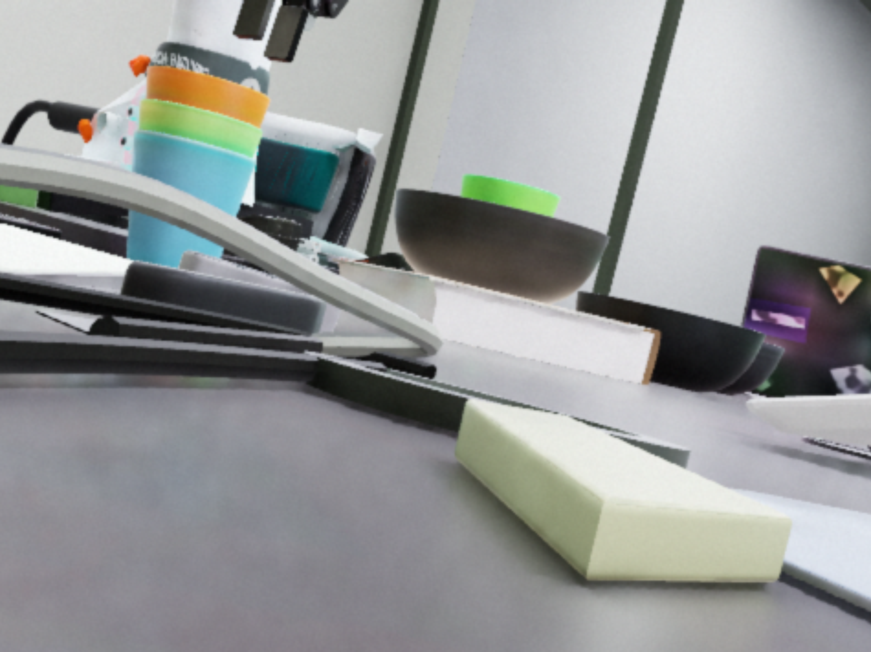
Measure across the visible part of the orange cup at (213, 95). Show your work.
Physical size ≈ 7.5 cm
Edges: (146, 78), (266, 109)
Size in pixels = √((266 − 146)² + (109 − 78)²) = 124 px
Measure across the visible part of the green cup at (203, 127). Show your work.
Physical size ≈ 7.5 cm
Edges: (139, 111), (258, 141)
Size in pixels = √((258 − 139)² + (141 − 111)²) = 123 px
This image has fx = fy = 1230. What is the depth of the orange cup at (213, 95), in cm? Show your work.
Distance = focal length × physical size ÷ size in pixels = 1230 × 7.5 ÷ 124 = 74.4 cm
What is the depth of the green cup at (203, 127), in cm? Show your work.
Distance = focal length × physical size ÷ size in pixels = 1230 × 7.5 ÷ 123 = 75.0 cm
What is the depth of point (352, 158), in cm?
144.8
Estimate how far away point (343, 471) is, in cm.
15.1
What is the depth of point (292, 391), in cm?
23.7
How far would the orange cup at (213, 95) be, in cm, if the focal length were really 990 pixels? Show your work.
Distance = focal length × physical size ÷ size in pixels = 990 × 7.5 ÷ 124 = 59.9 cm
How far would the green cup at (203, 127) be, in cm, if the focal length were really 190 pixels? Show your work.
Distance = focal length × physical size ÷ size in pixels = 190 × 7.5 ÷ 123 = 11.6 cm
